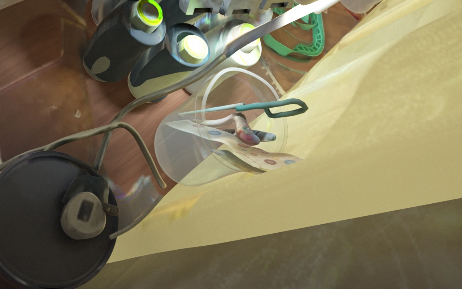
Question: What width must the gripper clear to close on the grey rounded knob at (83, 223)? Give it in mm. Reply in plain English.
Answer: The width of the grey rounded knob at (83, 223) is 38 millimeters.

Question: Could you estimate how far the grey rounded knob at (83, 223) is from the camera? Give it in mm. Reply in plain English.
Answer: From the lens, the grey rounded knob at (83, 223) is about 476 millimeters away.

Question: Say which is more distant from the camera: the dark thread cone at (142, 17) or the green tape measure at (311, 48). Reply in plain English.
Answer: Given the dark thread cone at (142, 17) and the green tape measure at (311, 48), the farther one from the lens is the green tape measure.

